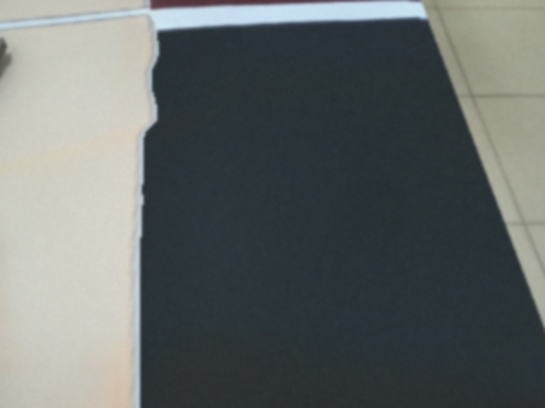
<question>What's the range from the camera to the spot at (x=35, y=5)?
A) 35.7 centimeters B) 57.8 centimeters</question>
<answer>A</answer>
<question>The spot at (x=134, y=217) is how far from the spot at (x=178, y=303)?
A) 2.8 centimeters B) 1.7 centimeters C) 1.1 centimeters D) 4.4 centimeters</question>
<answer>D</answer>
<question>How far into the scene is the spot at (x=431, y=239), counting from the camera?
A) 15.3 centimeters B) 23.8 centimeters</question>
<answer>B</answer>
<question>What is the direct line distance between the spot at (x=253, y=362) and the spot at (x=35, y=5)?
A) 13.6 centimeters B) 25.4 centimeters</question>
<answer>B</answer>
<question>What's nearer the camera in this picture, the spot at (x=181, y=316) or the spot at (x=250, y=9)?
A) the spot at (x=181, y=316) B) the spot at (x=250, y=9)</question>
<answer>A</answer>
